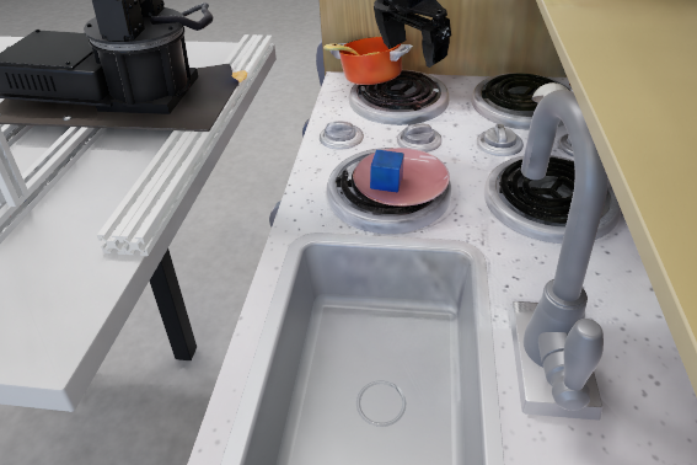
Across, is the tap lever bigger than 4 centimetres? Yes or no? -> no
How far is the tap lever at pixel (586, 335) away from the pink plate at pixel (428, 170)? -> 29.1 centimetres
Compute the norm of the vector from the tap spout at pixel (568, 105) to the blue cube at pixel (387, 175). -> 24.2 centimetres
